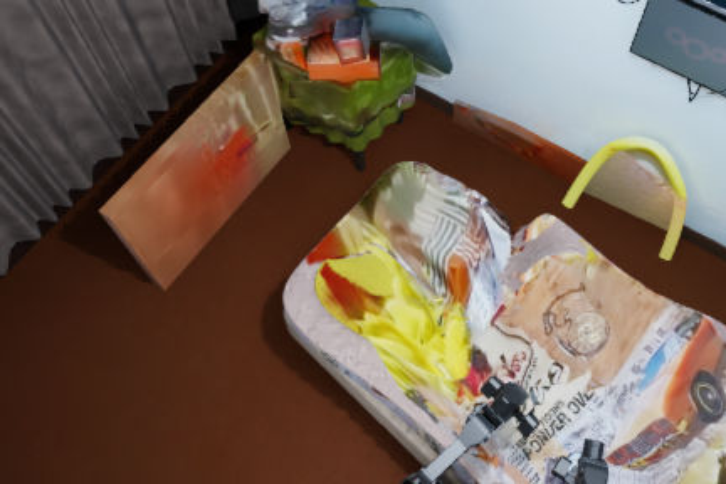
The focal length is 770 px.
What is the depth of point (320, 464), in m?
2.979
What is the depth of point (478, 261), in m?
2.916
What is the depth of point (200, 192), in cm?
315.7
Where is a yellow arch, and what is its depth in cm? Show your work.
Position in the image: (631, 162)
Edges: (588, 161), (685, 213)
Apparent size = sqrt((685 - 588)^2 + (213 - 161)^2) = 110 px
True size: about 45.4 cm
Depth = focal length * true size / apparent size = 770 * 45.4 / 110 = 317.8 cm
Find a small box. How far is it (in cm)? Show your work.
Position in the image: (345, 31)
Edges: (346, 18), (355, 63)
Apparent size = sqrt((355 - 346)^2 + (63 - 18)^2) = 46 px
True size: about 17.4 cm
Depth = focal length * true size / apparent size = 770 * 17.4 / 46 = 291.3 cm
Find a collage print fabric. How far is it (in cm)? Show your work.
Position in the image: (362, 294)
Edges: (325, 260), (472, 363)
Apparent size = sqrt((472 - 325)^2 + (363 - 260)^2) = 179 px
True size: about 65.7 cm
Depth = focal length * true size / apparent size = 770 * 65.7 / 179 = 282.6 cm
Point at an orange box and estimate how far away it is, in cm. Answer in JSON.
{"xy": [320, 61], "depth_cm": 294.6}
